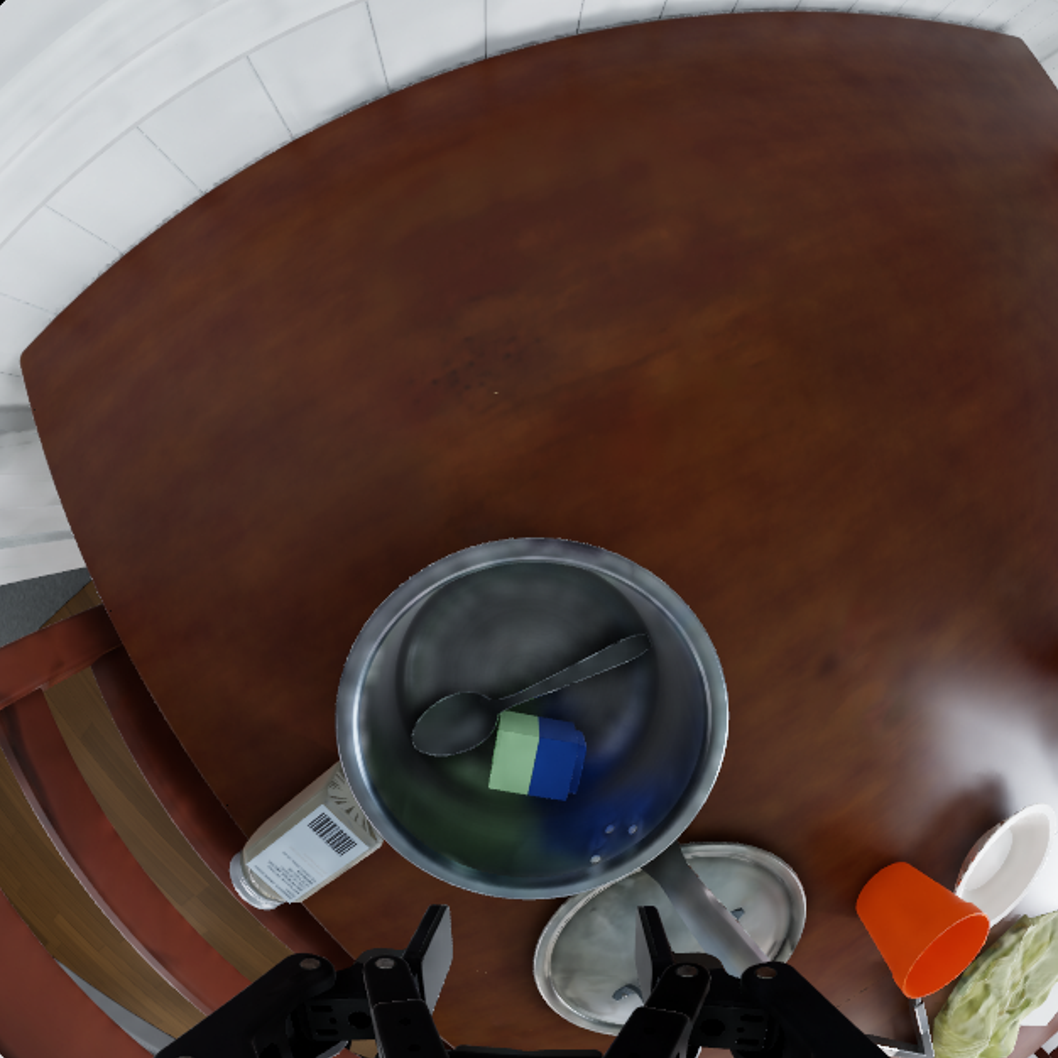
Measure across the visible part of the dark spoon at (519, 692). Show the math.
Real size ~ 12.4 cm
Opposite edges: (414, 745), (633, 635)
Size in pixels = sqrt((633 - 414)**2 + (745 - 635)**2) = 245 px
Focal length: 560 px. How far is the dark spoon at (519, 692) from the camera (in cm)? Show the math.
Depth = focal length * real size / size in pixels = 560 * 12.4 / 245 = 28.3 cm
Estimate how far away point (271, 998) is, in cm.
8.8
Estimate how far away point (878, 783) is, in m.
0.331
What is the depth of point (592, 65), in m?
0.238
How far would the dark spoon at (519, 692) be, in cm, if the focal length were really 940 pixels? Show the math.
Depth = focal length * real size / size in pixels = 940 * 12.4 / 245 = 47.6 cm
